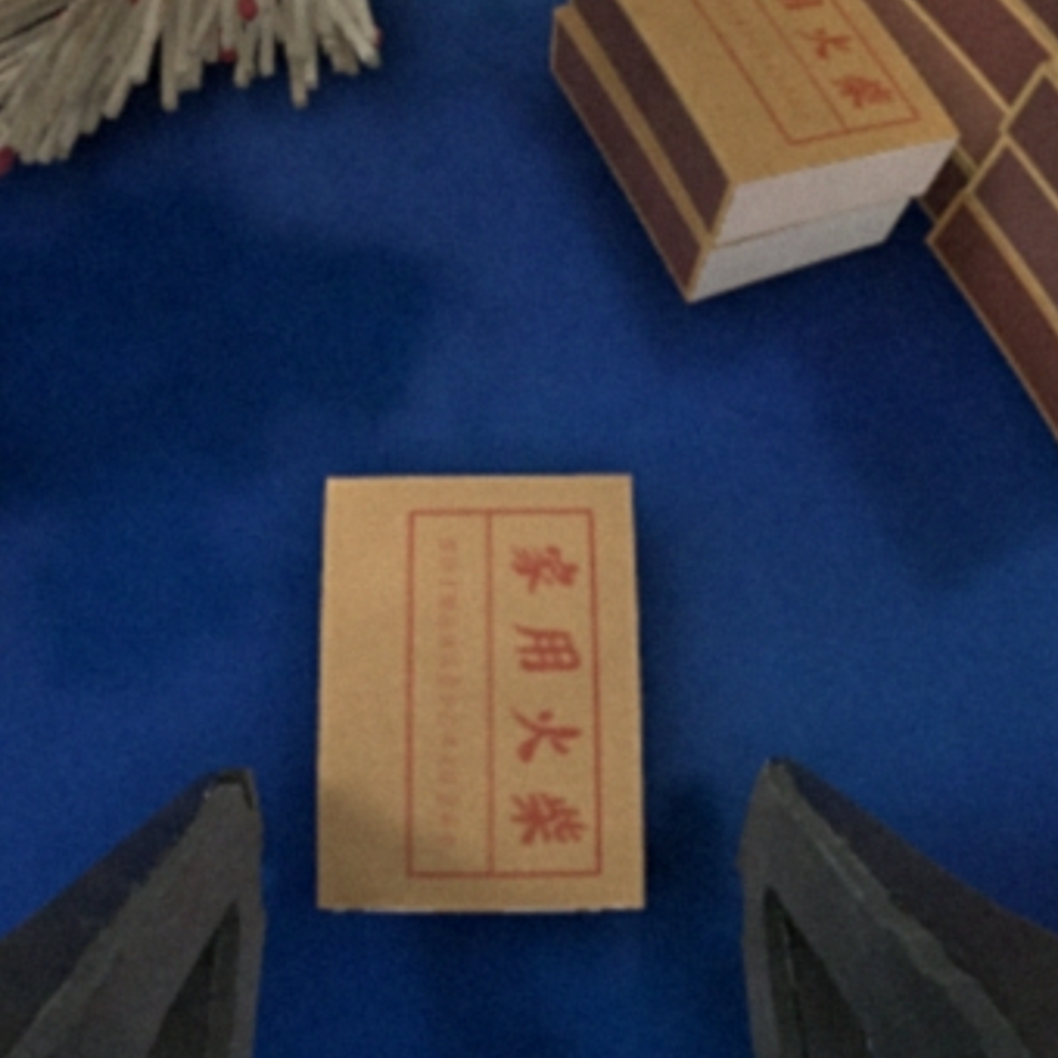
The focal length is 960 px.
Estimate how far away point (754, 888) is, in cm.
9.3
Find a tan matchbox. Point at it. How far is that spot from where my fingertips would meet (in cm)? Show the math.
Where the fingertips would meet: at (500, 815), depth ≈ 9.9 cm
Tan matchbox: at (511, 630), depth ≈ 10.8 cm
Forward = object depth - fingertip depth = 10.8 - 9.9 = 0.9 cm
Right of the fingertips ≈ 0.1 cm
Down from the fingertips ≈ -1.9 cm
Straight-line distance = √(forward² + right² + down²) = √(0.9² + 0.1² + (-1.9)²) = 2.1 cm
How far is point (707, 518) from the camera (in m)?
0.126
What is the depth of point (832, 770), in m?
0.118
